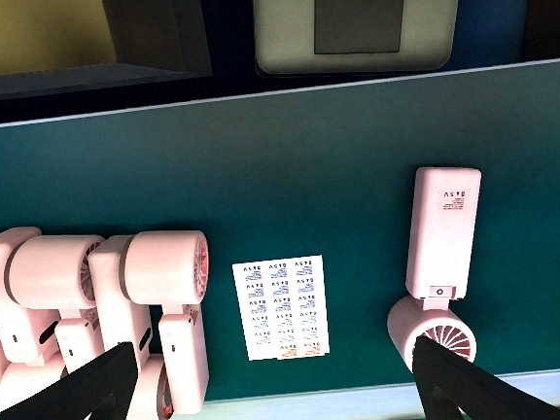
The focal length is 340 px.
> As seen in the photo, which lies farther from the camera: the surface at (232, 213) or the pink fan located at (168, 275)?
surface at (232, 213)
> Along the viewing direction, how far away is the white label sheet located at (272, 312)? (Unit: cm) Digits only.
33.5
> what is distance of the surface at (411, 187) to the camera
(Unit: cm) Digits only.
29.4
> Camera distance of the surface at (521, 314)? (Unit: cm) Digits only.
33.9
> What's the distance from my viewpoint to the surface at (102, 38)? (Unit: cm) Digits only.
38.8
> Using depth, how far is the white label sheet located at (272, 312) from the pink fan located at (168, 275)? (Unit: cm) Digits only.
12.2
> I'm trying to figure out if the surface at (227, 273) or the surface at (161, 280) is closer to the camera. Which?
surface at (161, 280)
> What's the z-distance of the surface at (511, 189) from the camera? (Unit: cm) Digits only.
29.5
